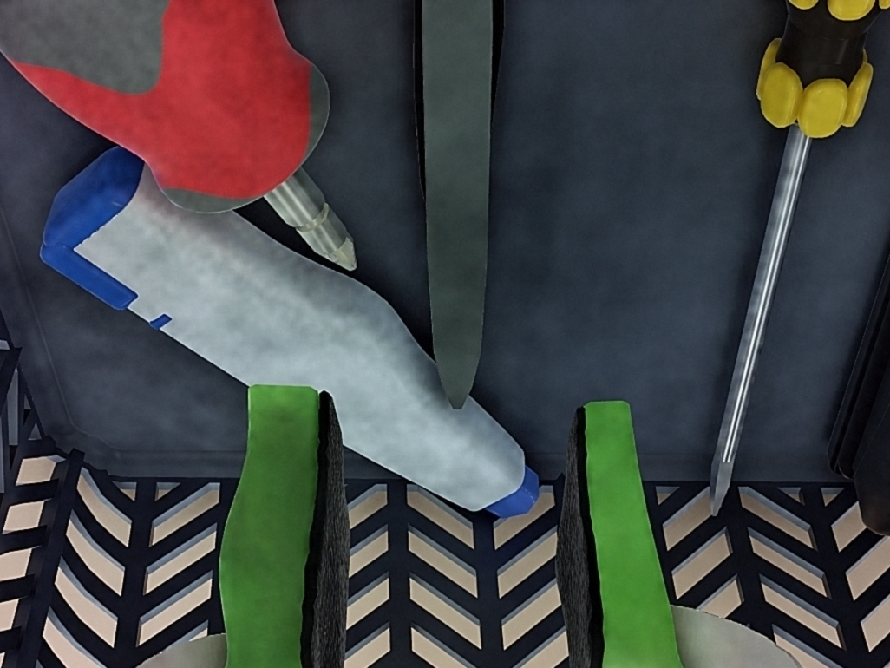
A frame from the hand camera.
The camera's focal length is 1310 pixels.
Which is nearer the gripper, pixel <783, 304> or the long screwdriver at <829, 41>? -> the long screwdriver at <829, 41>
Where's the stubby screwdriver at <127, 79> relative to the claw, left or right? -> left
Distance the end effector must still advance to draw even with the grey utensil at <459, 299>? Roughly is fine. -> approx. 6 centimeters
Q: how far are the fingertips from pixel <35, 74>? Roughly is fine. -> approx. 7 centimeters
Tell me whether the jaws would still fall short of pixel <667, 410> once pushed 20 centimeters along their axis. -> no
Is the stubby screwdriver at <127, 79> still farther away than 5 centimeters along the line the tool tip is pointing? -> no
